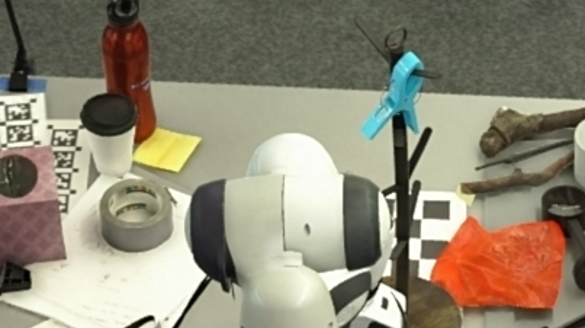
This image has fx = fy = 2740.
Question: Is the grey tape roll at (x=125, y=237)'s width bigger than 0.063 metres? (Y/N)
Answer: Y

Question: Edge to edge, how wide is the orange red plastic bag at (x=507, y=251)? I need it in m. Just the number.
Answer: 0.2

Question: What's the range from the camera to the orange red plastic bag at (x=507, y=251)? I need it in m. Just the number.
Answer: 3.9

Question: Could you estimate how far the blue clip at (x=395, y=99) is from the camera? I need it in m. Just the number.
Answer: 3.4

